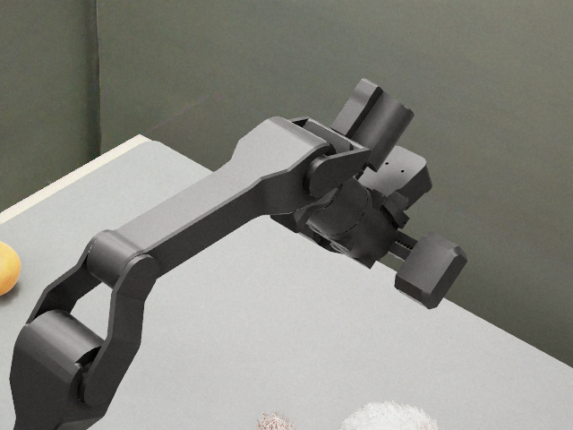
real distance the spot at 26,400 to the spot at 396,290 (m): 0.70
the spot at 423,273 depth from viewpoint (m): 1.18
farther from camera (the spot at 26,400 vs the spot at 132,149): spot at 132,149
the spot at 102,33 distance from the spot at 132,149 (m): 1.13
